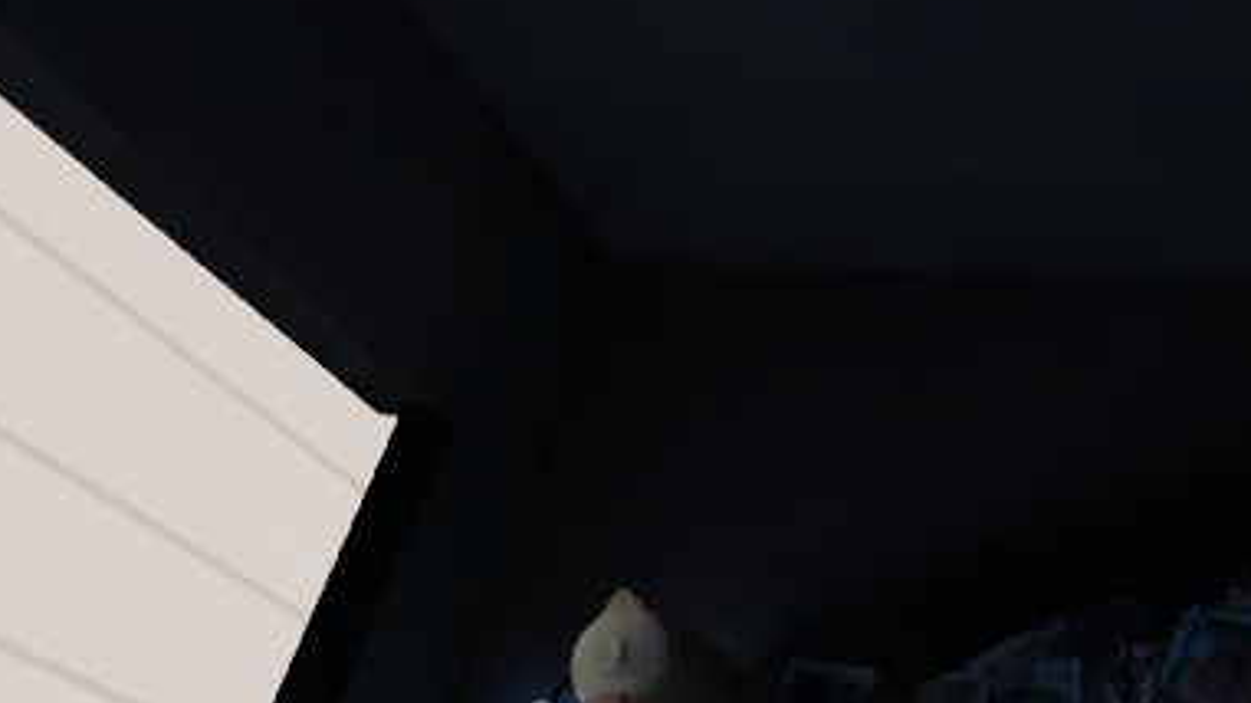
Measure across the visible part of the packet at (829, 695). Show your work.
Actual size ≈ 10.0 cm
Opposite edges: (782, 689), (866, 701)
Size in pixels = √((866 - 782)² + (701 - 689)²) = 85 px
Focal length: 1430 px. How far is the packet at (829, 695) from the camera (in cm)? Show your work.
Distance = focal length × actual size / size in pixels = 1430 × 10.0 / 85 = 168.2 cm
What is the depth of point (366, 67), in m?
1.58
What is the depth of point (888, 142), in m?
1.60
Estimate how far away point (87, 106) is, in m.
1.29
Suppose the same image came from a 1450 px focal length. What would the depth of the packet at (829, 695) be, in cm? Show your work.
Distance = focal length × actual size / size in pixels = 1450 × 10.0 / 85 = 170.6 cm
